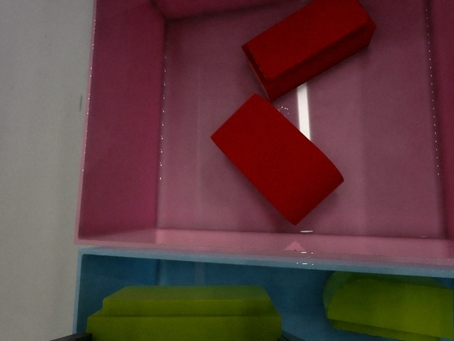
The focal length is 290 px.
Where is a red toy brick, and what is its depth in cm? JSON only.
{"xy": [265, 151], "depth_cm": 13.4}
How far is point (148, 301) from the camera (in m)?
0.100
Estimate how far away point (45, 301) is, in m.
0.209
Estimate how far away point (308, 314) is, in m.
0.160
